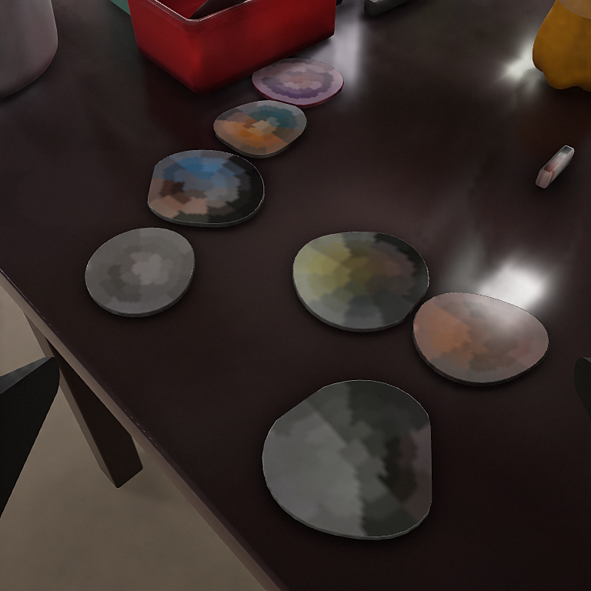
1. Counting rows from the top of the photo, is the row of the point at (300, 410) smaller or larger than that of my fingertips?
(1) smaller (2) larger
(2) larger
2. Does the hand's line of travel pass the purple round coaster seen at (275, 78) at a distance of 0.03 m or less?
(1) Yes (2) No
(2) No
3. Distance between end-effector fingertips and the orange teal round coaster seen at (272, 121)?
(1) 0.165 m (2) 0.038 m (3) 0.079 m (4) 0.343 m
(4) 0.343 m
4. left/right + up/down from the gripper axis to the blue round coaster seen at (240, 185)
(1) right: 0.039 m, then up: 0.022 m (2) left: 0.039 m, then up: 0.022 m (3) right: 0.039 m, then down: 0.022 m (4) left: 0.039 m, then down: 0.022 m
(4) left: 0.039 m, then down: 0.022 m
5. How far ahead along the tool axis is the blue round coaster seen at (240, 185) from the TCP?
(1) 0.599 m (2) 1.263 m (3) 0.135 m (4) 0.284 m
(4) 0.284 m
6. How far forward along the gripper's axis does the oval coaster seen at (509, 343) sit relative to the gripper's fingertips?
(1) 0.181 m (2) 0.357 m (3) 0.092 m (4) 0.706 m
(1) 0.181 m
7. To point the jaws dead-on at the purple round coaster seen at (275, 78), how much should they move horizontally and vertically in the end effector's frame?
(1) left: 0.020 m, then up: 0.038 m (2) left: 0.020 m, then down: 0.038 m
(1) left: 0.020 m, then up: 0.038 m
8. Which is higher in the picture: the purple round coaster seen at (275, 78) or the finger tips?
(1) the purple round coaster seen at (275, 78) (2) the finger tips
(1) the purple round coaster seen at (275, 78)
